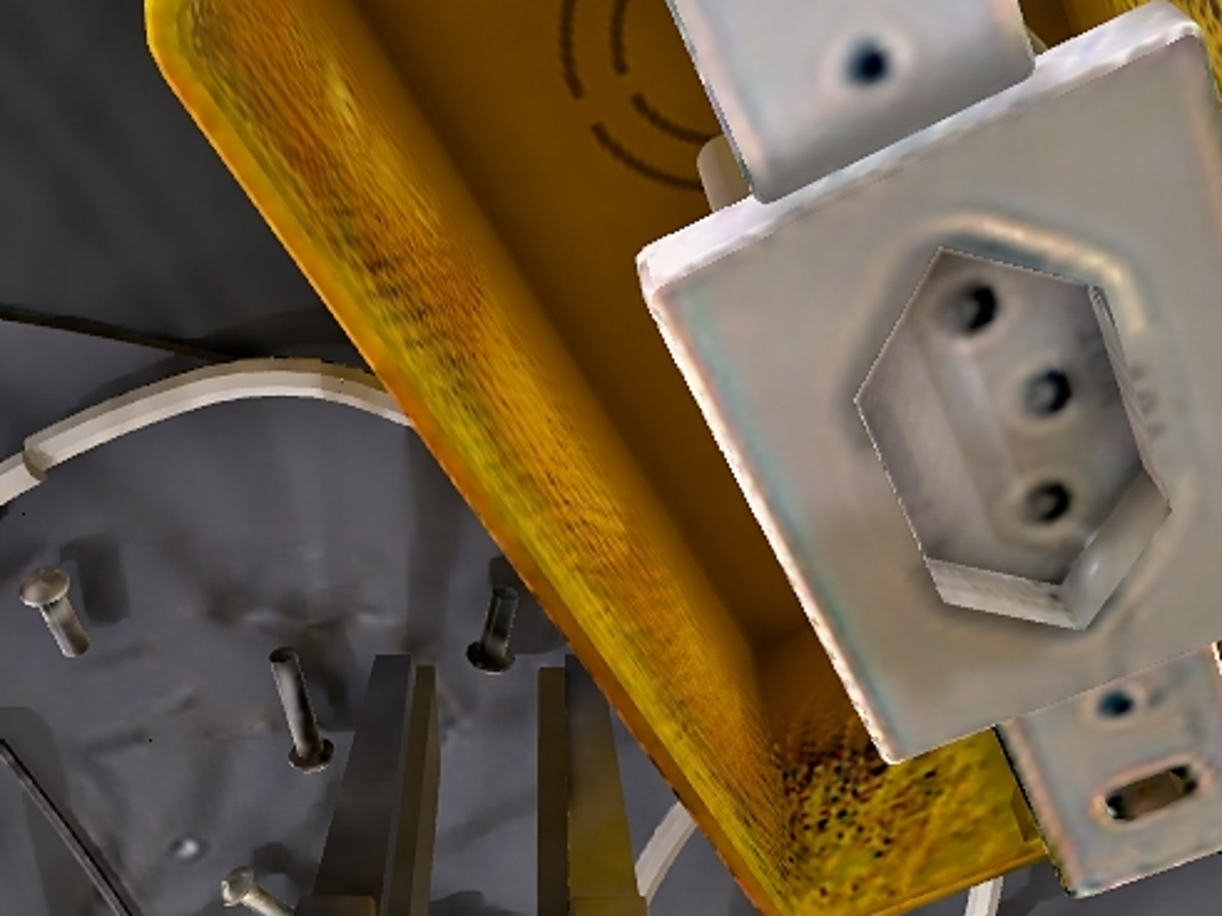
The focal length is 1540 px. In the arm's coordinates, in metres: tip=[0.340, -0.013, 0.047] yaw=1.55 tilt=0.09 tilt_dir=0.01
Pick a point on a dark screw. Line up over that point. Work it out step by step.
Dark screw: at (503, 603)
Spot straight below the gripper: (491, 649)
Error right in the picture ≈ 0.002 m
Error up in the picture ≈ 0.011 m
Picture right, in the arm's axes = (cos(yaw), sin(yaw)) = (cos(1.55), sin(1.55)) = (0.021, 1.000)
Picture up, in the arm's axes = (-sin(yaw), cos(yaw)) = (-1.000, 0.021)
Move = error right * picture right + error up * picture up = 0.002 * (0.021, 1.000) + 0.011 * (-1.000, 0.021) = (-0.011, 0.002) m
New position = tip + move = (0.340, -0.013) + (-0.011, 0.002) = (0.329, -0.011) m
Distance to move = sqrt((-0.011)^2 + 0.002^2) = 0.011 m
Lined up already (within 0.02 m)? 0.011 < 0.02, so yes
